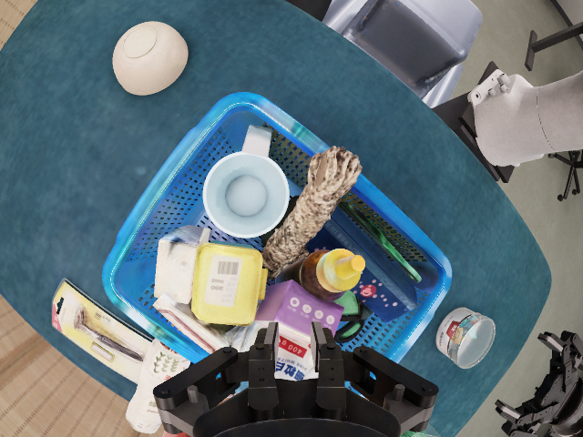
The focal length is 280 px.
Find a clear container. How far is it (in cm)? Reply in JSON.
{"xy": [452, 323], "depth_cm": 40.0}
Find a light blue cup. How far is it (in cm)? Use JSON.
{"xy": [246, 179], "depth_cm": 35.0}
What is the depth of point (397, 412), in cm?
9.4
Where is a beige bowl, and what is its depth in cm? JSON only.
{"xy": [137, 71], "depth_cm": 27.8}
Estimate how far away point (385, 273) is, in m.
0.30
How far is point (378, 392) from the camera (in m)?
0.12
